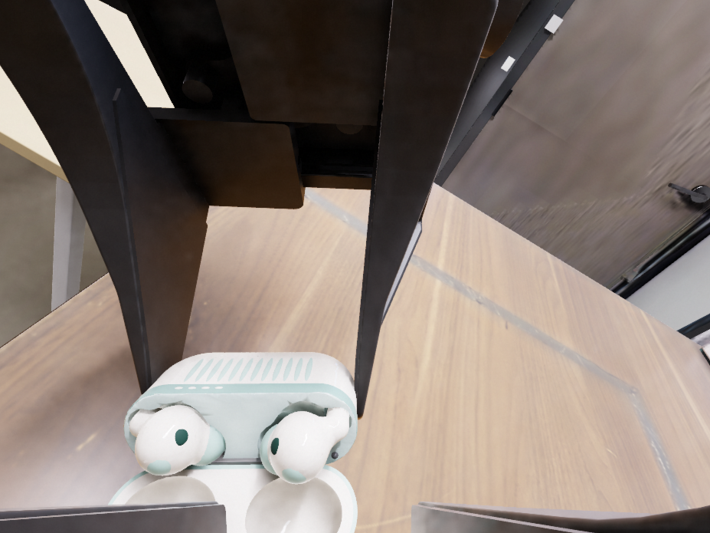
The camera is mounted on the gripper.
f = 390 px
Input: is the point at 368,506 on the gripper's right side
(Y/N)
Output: Y.
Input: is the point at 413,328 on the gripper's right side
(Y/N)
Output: Y.
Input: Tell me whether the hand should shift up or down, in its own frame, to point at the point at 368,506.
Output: down
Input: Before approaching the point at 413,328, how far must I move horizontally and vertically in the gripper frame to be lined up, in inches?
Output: 2.0 to the right / 2.5 down
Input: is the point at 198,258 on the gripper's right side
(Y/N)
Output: N.
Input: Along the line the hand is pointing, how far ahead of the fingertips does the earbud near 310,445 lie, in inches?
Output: 0.8
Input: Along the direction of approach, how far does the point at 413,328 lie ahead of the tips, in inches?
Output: 9.8
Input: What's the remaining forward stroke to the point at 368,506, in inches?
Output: 4.8
